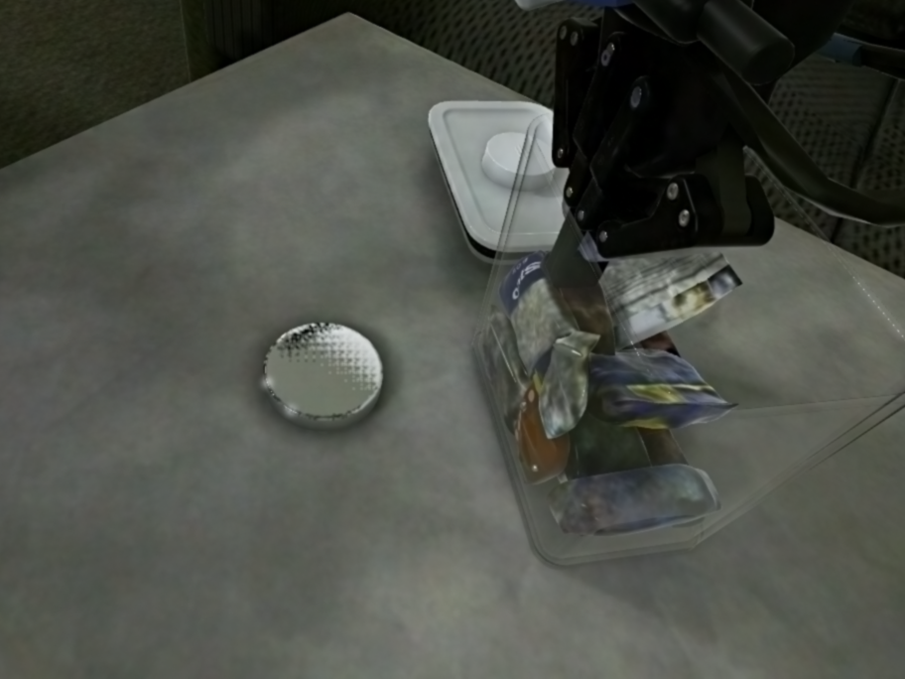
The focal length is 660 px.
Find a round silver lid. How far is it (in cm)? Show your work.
Location: (323, 365)
Edges: (262, 377), (383, 377)
Size in the image = 383 - 262 = 121 px
Physical size ≈ 6.3 cm
Distance = focal length * physical size / size in the image = 660 * 6.3 / 121 = 34.4 cm
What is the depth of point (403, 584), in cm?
29.3
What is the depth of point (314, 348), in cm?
35.8
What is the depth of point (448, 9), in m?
0.74
